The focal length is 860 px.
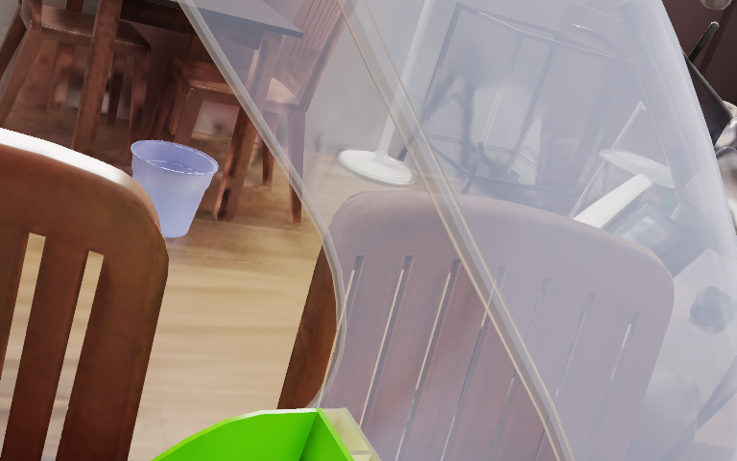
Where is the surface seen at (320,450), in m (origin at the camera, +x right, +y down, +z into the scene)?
(-0.014, 0.063, 0.247)

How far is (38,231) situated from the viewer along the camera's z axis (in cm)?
62.9

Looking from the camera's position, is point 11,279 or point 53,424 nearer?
point 11,279

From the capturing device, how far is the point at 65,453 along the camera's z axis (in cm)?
67.6

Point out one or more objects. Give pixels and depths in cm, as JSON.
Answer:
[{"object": "chair", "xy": [45, 188], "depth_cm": 62.3}]

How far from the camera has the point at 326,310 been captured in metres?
0.75

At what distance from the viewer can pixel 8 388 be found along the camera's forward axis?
1.80 metres

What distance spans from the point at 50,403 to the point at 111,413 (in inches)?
1.84

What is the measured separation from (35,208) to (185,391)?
4.665 ft

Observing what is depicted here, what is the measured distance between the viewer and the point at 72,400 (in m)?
0.67

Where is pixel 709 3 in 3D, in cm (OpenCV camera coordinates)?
(42.8, -28.5, 107.9)

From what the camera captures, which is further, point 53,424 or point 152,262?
point 53,424

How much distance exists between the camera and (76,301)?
0.65 meters

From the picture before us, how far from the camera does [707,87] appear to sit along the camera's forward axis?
1.15 meters

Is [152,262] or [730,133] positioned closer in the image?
[152,262]

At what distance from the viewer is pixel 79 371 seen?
0.66 m

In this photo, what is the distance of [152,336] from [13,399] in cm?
11.2

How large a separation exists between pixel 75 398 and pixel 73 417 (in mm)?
16
